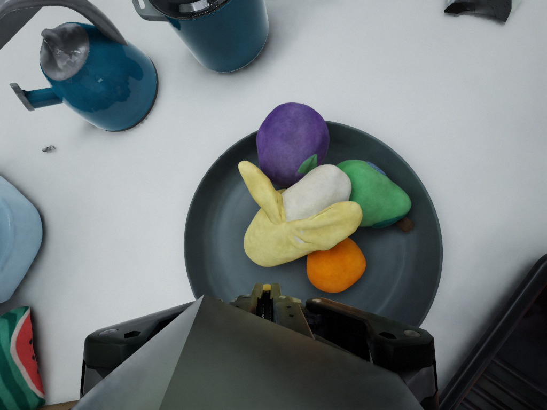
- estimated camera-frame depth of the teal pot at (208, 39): 22.8 centimetres
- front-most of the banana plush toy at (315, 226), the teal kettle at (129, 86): the banana plush toy
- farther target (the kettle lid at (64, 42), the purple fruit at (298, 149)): the kettle lid
